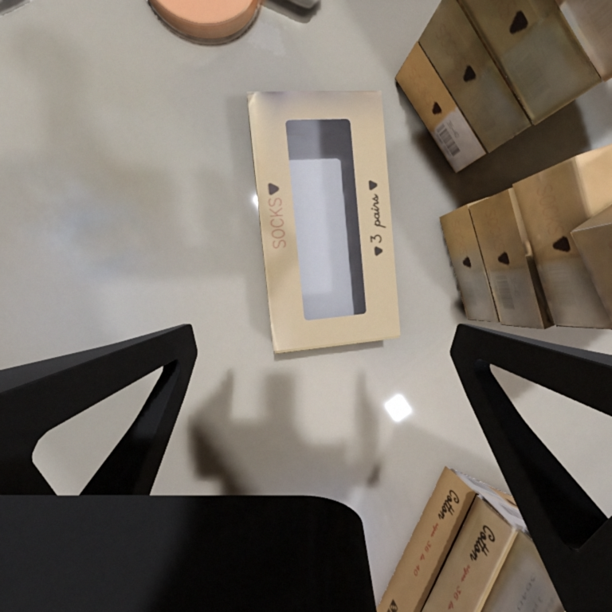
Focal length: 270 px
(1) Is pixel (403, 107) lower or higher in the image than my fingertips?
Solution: higher
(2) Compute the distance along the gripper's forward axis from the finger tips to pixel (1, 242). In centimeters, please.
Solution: 11.0
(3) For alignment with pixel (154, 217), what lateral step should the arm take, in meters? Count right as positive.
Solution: -0.125
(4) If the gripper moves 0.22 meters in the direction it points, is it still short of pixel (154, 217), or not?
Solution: no
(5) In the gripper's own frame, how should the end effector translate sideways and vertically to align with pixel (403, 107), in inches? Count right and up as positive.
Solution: [3.0, 4.1]
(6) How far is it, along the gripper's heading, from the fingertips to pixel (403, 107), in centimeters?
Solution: 19.8
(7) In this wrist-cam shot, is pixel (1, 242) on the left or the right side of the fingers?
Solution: left
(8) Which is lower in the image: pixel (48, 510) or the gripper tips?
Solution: pixel (48, 510)
